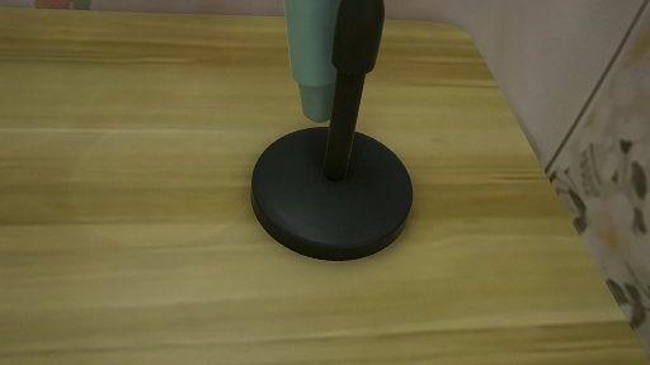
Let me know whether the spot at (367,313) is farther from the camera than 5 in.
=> yes
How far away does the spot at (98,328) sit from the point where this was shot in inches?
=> Measured from the camera, the spot at (98,328) is 9.7 in away.
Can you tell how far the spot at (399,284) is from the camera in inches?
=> The camera's distance to the spot at (399,284) comes out to 11.1 in.
